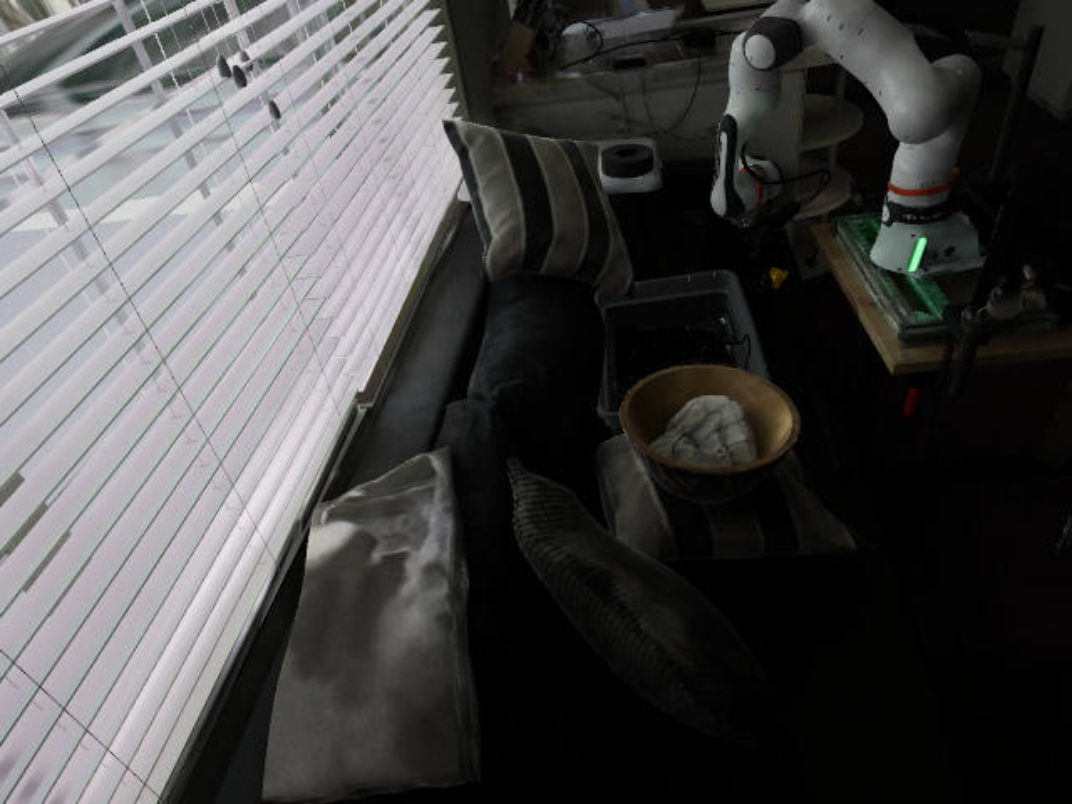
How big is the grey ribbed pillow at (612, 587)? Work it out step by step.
Actual size ~ 55.8 cm
Edges: (510, 485), (783, 758)
Size in the image = sqrt((783 - 510)**2 + (758 - 485)**2) = 386 px
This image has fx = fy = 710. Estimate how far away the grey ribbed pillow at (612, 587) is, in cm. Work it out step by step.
Depth = focal length * actual size / size in the image = 710 * 55.8 / 386 = 102.6 cm
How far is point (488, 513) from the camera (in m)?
1.16
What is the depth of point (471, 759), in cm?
85.1
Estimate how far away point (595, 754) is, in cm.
121.0
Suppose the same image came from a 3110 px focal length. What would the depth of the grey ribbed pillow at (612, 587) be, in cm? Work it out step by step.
Depth = focal length * actual size / size in the image = 3110 * 55.8 / 386 = 449.6 cm
